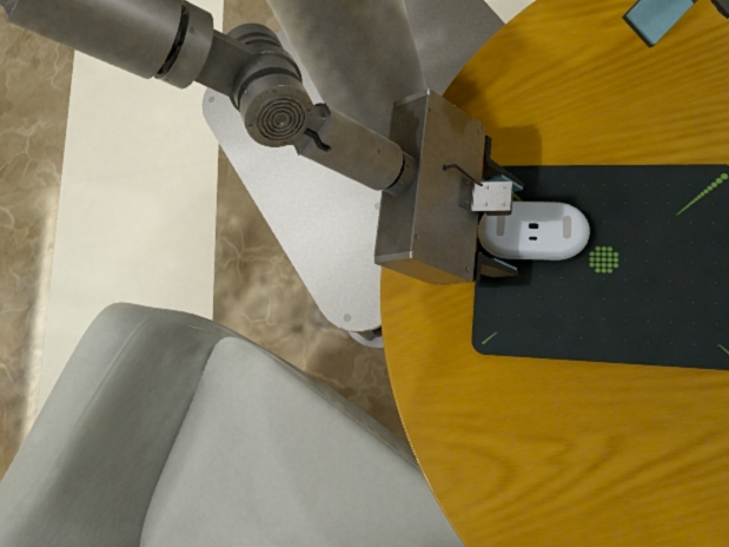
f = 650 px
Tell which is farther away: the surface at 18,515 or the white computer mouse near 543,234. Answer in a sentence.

I think the surface at 18,515.

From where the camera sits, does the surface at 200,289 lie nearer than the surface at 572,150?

No.

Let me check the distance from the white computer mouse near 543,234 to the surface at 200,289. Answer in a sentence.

My estimate is 111.7 cm.

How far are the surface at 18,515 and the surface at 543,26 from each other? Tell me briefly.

Close to 90.6 cm.

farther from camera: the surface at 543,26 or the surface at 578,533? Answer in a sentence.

That's the surface at 543,26.

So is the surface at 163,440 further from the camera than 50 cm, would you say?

Yes.

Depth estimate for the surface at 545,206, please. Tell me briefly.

About 65.1 cm from the camera.

